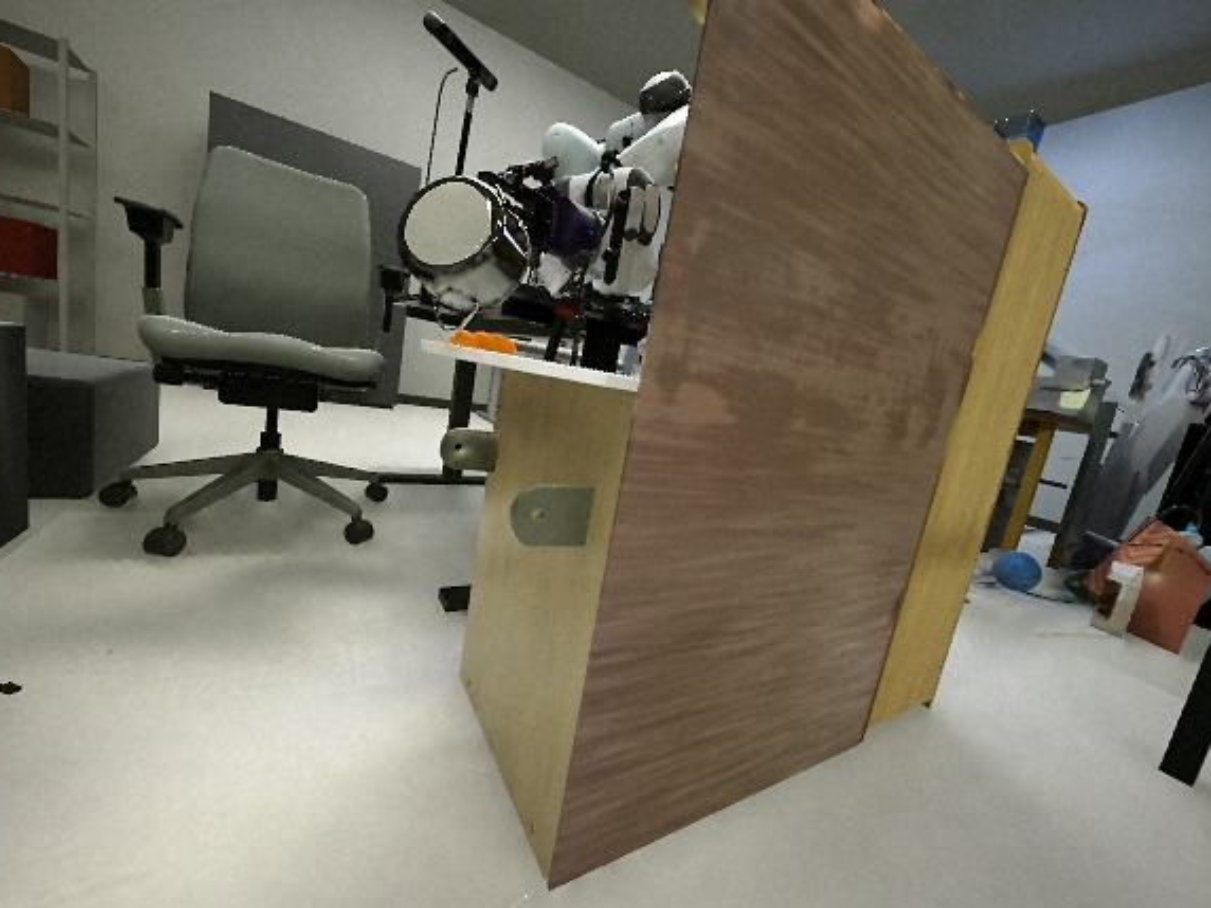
A gripper closing on the silver pot at <435, 227> needs an opening of about 11.8 cm.
The estimated depth of the silver pot at <435, 227> from the camera is 48.0 cm.
